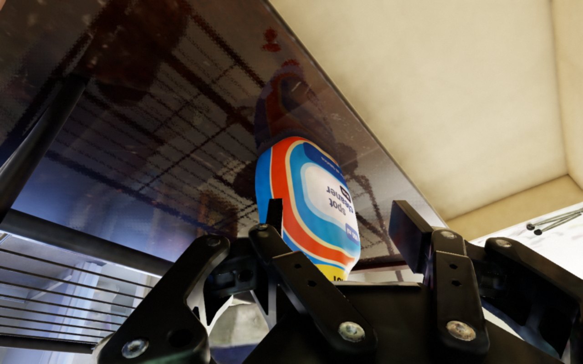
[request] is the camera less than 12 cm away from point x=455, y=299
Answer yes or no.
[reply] yes
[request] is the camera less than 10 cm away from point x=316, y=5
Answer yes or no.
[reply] no
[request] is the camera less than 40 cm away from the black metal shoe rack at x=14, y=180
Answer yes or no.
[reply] yes
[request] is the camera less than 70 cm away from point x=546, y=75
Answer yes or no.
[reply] yes
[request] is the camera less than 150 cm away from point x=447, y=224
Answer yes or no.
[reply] yes
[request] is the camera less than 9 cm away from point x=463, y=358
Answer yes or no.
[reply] yes
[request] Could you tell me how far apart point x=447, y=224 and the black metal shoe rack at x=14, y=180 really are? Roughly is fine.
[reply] 80 cm
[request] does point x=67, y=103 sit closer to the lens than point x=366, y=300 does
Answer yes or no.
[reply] no
